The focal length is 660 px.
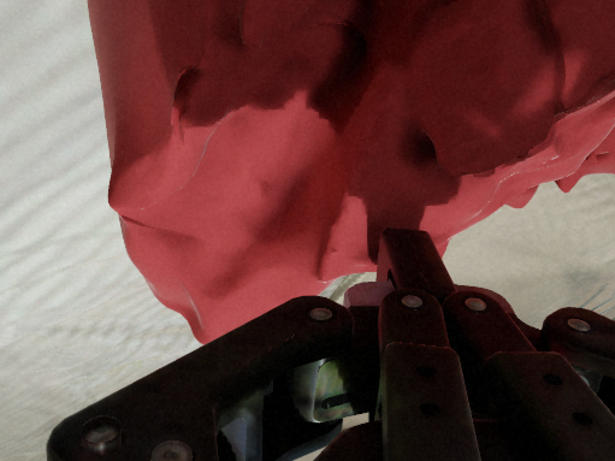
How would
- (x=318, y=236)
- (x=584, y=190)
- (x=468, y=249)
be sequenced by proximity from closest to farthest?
1. (x=318, y=236)
2. (x=584, y=190)
3. (x=468, y=249)

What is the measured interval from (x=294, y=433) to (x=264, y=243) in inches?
3.23

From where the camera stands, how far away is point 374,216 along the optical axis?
17.4cm

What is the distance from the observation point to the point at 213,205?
190 millimetres

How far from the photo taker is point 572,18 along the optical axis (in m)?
0.137

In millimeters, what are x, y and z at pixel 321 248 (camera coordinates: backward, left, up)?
(-186, -4, -5)

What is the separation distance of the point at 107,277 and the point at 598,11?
0.484 meters

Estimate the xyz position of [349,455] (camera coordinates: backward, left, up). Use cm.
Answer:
(-9.0, -0.6, -3.1)

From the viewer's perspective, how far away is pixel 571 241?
0.577m

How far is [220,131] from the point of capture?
0.574 ft

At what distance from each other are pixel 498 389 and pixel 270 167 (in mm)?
107

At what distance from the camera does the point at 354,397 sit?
0.124 m

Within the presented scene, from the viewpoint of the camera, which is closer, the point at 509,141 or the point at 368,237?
the point at 509,141

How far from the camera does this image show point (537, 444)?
90mm

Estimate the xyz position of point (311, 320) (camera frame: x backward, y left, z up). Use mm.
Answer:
(-118, -1, -16)

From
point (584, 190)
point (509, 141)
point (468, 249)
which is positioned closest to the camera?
point (509, 141)

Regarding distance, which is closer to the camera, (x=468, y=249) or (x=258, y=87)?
(x=258, y=87)

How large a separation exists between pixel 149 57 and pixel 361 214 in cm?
6.9

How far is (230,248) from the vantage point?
0.200 metres

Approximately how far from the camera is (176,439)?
8.7 cm

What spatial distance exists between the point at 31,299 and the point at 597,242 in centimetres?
48.4

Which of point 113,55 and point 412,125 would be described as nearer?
point 412,125
